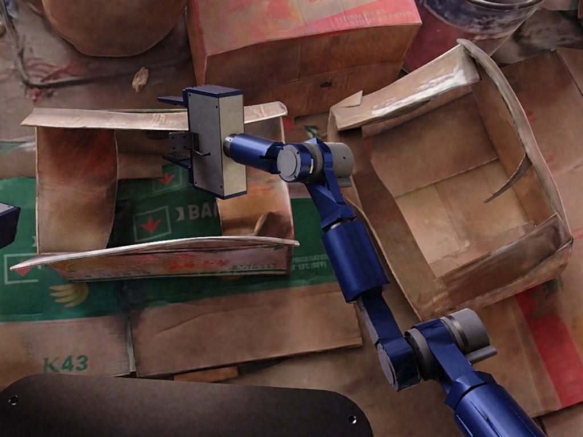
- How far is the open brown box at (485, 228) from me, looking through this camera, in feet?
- 4.4 ft
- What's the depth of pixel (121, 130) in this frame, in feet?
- 4.2 ft
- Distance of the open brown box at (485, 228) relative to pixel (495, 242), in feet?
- 0.2 ft
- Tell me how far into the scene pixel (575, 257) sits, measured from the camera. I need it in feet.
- 4.3 ft
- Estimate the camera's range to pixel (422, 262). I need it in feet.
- 3.6 ft
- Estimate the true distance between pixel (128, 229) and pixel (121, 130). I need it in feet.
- 0.6 ft
